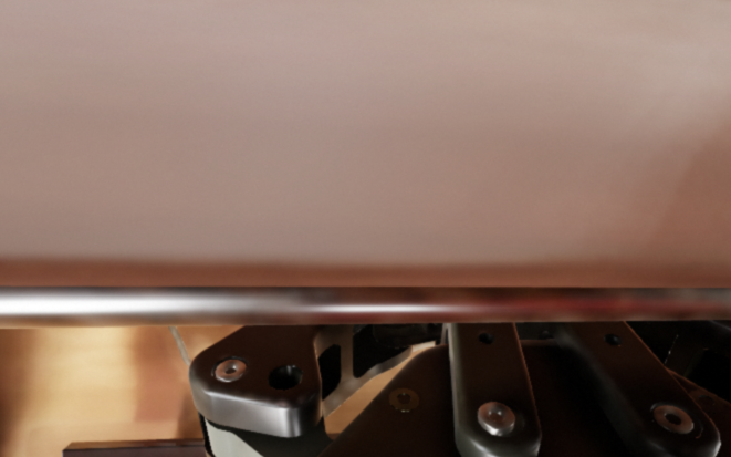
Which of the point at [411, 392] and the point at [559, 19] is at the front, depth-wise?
The point at [559, 19]

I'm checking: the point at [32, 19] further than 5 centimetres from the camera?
No

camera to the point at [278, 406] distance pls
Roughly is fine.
8 centimetres

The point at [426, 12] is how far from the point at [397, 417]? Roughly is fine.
7 centimetres

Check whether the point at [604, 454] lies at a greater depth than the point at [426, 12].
Yes

